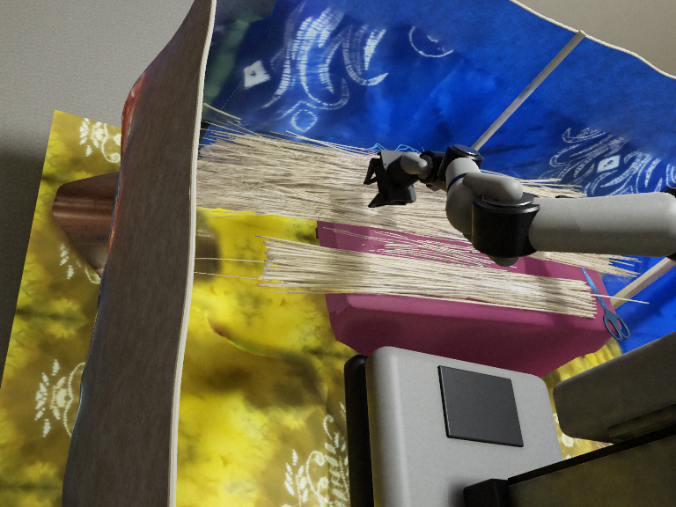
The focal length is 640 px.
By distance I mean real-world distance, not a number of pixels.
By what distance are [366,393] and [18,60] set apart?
1.05m

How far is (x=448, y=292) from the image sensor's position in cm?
133.2

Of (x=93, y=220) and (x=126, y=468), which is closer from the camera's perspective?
(x=126, y=468)

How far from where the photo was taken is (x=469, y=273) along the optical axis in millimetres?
1386

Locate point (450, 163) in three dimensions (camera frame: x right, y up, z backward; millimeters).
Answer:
(182, 146, -1043)

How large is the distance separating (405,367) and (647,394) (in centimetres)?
48.3

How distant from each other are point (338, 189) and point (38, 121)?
0.66m

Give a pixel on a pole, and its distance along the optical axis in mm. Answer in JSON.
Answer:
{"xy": [484, 139], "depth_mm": 1444}

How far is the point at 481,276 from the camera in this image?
139.3 cm

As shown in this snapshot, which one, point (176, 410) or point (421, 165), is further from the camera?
point (421, 165)

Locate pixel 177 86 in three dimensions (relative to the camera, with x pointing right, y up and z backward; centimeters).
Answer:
(-20.3, 21.0, -81.0)

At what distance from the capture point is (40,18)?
59.03 inches

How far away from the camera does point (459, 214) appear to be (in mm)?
858

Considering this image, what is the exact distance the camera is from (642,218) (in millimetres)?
753

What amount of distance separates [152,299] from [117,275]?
258mm

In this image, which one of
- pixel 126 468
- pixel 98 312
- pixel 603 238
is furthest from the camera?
pixel 98 312

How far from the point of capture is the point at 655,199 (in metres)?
0.76

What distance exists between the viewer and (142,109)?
0.98 metres
